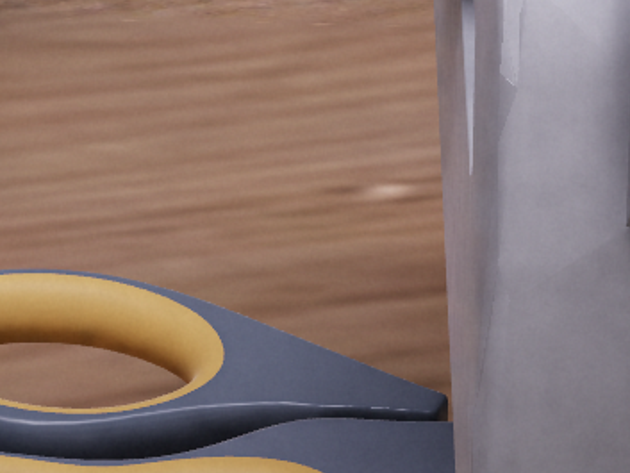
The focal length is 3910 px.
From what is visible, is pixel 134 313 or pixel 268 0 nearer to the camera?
pixel 134 313

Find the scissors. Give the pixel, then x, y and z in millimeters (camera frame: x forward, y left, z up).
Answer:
[254,382], at (512, 8, -19)

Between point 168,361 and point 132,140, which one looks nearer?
point 168,361

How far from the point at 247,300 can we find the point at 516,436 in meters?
0.222

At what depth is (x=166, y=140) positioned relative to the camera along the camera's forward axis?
645 mm

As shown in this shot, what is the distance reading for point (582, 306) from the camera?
375 millimetres

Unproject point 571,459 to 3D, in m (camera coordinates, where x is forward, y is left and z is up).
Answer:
(0.381, -0.025, -0.022)

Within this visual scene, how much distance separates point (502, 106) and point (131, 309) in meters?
0.167

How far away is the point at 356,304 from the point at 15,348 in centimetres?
5.3

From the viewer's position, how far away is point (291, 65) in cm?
67.0

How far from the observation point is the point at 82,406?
57.2 centimetres

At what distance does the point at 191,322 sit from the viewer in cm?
52.5

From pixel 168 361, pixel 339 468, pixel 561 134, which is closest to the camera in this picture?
pixel 561 134

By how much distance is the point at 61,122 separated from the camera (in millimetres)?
650

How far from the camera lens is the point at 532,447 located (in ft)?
1.248

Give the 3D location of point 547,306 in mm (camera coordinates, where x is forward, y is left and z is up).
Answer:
(375, -22, -7)

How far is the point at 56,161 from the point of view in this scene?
0.638 meters

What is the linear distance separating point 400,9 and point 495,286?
0.318 meters
